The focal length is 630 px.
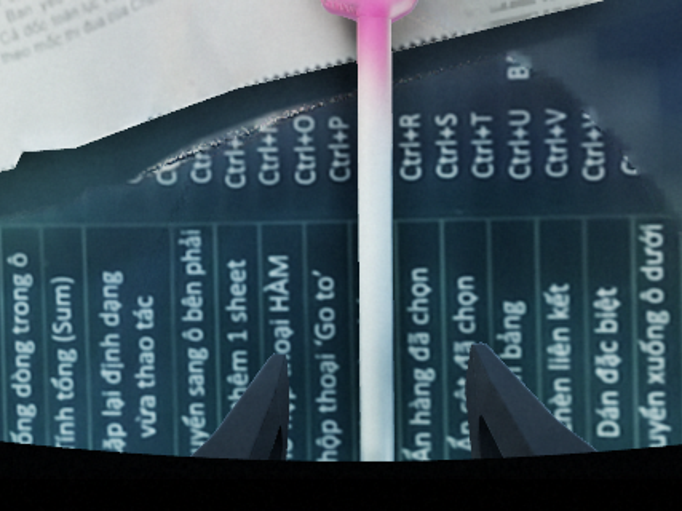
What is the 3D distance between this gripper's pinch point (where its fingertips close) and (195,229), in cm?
6.6

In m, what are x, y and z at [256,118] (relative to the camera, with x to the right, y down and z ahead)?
(-0.023, -0.036, 0.168)

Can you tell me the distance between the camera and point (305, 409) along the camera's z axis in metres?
0.167

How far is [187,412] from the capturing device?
0.559 ft

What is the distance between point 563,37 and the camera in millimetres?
160

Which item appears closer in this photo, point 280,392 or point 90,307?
point 280,392

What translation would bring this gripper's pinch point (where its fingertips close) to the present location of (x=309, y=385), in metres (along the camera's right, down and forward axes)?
(-0.016, 0.010, 0.032)

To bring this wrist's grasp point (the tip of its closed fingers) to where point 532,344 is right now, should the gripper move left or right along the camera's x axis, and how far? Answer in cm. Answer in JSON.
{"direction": "right", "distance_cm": 4.2}

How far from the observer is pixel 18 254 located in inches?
6.87

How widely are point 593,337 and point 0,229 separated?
0.532 feet

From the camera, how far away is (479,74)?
16.2 centimetres

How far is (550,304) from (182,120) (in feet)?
0.357

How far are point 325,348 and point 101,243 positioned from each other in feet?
0.221

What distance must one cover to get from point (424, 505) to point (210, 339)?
0.156 m

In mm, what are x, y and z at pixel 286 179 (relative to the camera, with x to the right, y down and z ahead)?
(-14, -20, 167)

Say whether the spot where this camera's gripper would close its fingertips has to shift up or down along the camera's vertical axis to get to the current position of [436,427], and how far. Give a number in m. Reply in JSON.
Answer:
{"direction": "down", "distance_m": 0.021}

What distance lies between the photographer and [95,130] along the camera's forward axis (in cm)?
15.6

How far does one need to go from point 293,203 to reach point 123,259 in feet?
0.160

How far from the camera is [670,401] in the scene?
15.9 centimetres

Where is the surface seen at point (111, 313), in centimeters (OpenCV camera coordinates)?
(-6.3, 1.6, 17.2)

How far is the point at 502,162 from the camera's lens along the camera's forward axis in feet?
0.530

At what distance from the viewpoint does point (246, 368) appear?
0.554 feet

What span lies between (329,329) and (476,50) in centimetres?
8.3

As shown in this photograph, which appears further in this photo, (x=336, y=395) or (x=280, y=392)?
(x=336, y=395)
